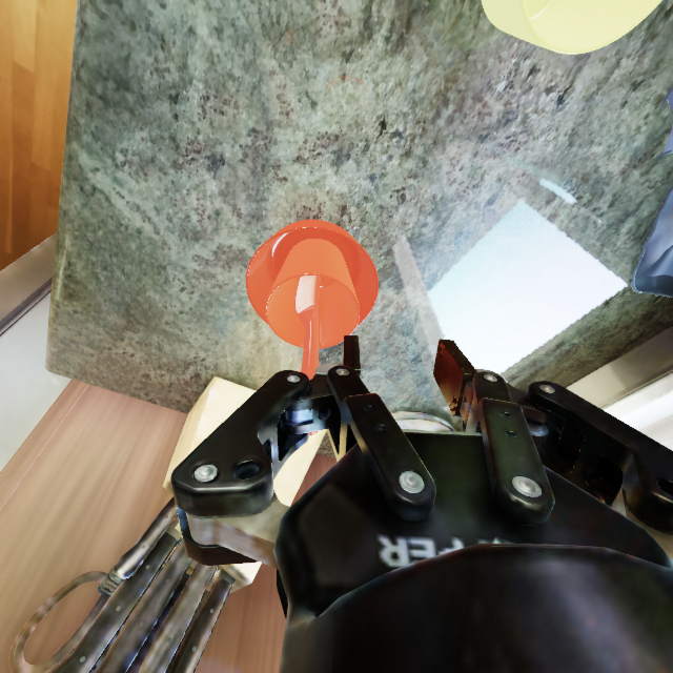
the surface at (657,496) range from camera ... 0.077 m
real distance the surface at (651,443) to the surface at (297,572) ... 0.104 m
sensor-to-surface at (651,443) distance ... 0.094 m
the surface at (175,577) camera range ... 0.287 m
real distance the surface at (657,496) to the surface at (223,527) ... 0.102 m
depth to the surface at (223,527) ... 0.077 m
the surface at (481,538) depth value ... 0.068 m
